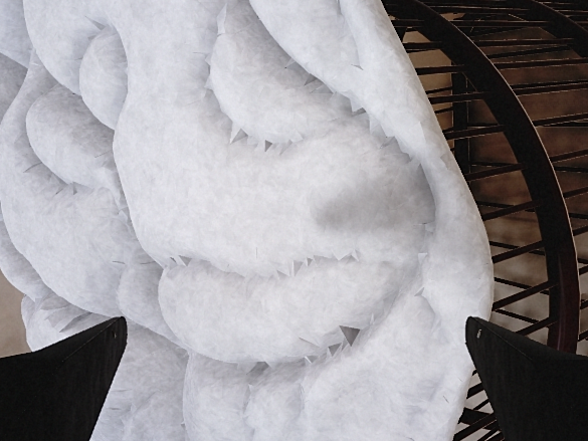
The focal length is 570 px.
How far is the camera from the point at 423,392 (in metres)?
0.186

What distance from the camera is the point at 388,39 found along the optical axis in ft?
0.552

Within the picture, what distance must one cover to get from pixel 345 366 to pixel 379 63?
0.332ft

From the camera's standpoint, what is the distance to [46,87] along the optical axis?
10.46 inches

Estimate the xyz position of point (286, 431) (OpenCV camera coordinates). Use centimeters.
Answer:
(-0.3, 8.1, 21.8)

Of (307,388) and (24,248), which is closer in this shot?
(307,388)

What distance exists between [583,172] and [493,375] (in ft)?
1.535

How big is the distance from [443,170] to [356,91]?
3.7cm

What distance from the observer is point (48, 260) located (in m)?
0.259

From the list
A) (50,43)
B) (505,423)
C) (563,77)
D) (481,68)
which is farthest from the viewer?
(563,77)

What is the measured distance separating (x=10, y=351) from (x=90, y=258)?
0.275m

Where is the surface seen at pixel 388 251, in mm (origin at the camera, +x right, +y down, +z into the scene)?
(30, 10, 180)

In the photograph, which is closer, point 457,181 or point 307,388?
point 457,181

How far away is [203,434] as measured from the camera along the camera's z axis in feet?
0.788

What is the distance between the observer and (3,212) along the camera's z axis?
0.901 feet

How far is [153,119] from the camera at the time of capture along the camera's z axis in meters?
0.204

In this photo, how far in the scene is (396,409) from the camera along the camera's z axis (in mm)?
195

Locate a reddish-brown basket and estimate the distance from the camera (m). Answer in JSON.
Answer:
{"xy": [515, 119], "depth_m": 0.302}
